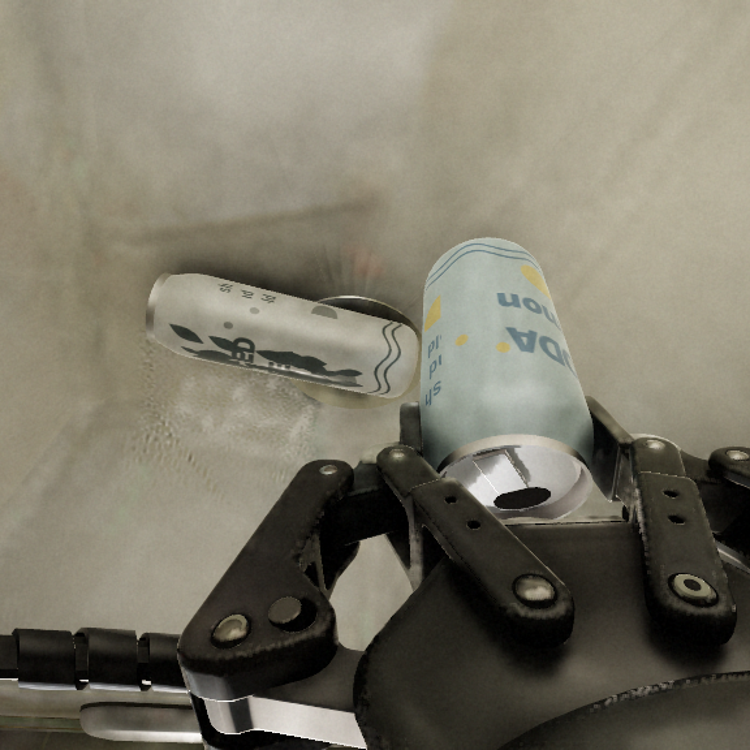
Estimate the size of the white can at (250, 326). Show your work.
Physical size ≈ 15.5 cm
Edges: (147, 305), (416, 361)
Apparent size = √((416 − 147)² + (361 − 305)²) = 275 px
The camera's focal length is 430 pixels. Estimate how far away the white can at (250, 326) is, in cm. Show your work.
Depth = focal length × physical size ÷ apparent size = 430 × 15.5 ÷ 275 = 24.2 cm
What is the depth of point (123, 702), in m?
0.268
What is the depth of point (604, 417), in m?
0.142
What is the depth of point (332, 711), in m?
0.066
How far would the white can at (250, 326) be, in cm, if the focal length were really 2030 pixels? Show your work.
Depth = focal length × physical size ÷ apparent size = 2030 × 15.5 ÷ 275 = 114.4 cm
